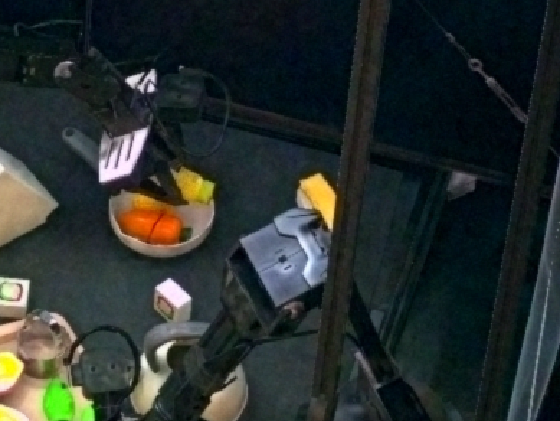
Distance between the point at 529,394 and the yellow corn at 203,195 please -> 0.87 meters
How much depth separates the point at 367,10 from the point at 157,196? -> 1.34 meters
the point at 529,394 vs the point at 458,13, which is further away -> the point at 458,13
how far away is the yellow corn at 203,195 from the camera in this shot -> 4.48 meters
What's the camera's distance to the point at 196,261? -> 4.50 meters
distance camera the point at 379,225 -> 4.55 meters
